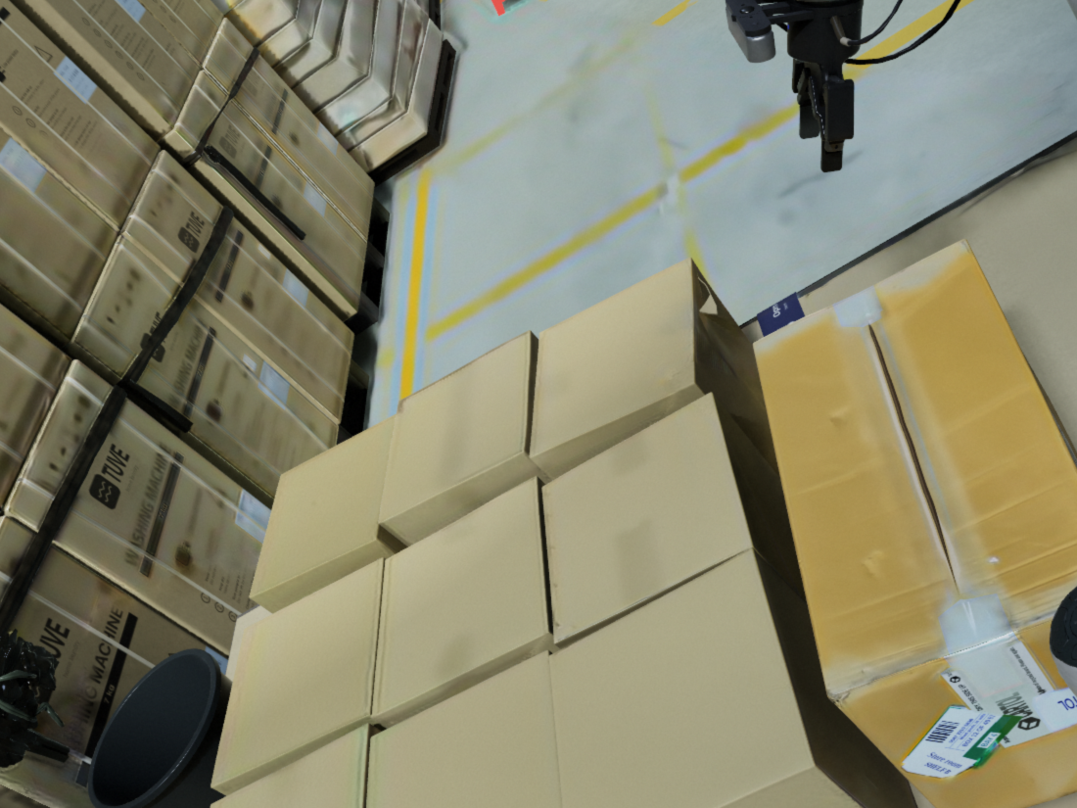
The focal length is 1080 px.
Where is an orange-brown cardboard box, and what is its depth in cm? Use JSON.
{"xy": [901, 522], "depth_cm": 98.9}
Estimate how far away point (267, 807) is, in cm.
129.9
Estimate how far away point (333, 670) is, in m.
1.390
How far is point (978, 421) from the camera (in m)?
1.005
